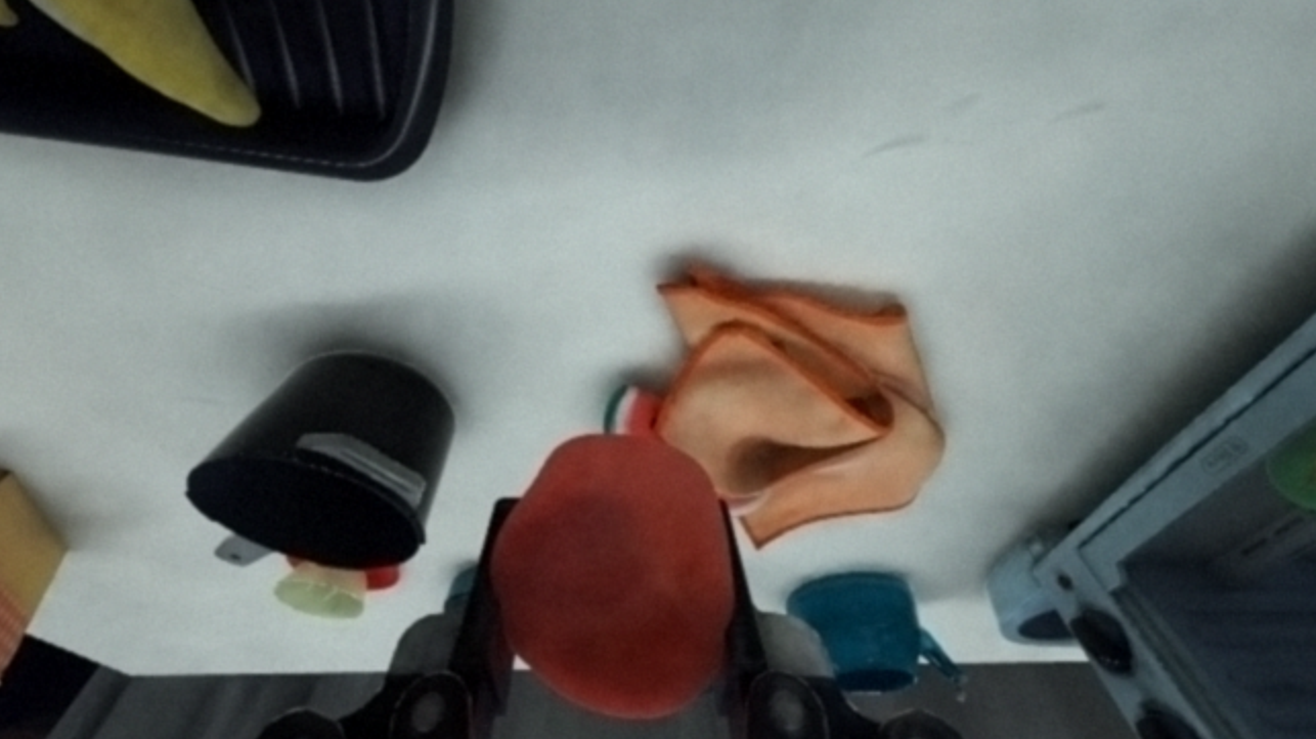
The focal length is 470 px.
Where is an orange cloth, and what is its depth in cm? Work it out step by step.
Location: (758, 394)
Opposite edges: (654, 427), (918, 352)
Size in the image = √((918 - 654)² + (427 - 352)²) = 274 px
Real size ≈ 15.2 cm
Distance = focal length × real size / size in the image = 470 × 15.2 / 274 = 26.1 cm
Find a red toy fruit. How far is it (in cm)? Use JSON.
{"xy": [639, 635], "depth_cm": 7.6}
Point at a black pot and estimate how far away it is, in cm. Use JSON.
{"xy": [383, 430], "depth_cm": 24.2}
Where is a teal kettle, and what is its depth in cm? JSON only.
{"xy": [862, 613], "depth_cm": 42.1}
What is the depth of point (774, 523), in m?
0.370
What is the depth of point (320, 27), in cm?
17.4
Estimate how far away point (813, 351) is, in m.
0.262
